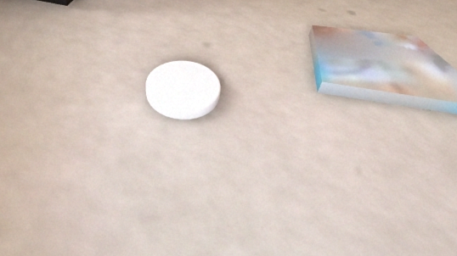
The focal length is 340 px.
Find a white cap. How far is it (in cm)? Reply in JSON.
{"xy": [166, 97], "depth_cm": 20.4}
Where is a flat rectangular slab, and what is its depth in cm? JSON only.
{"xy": [394, 69], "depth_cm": 25.0}
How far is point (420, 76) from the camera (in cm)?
24.6
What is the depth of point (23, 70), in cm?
22.1
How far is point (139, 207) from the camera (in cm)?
16.2
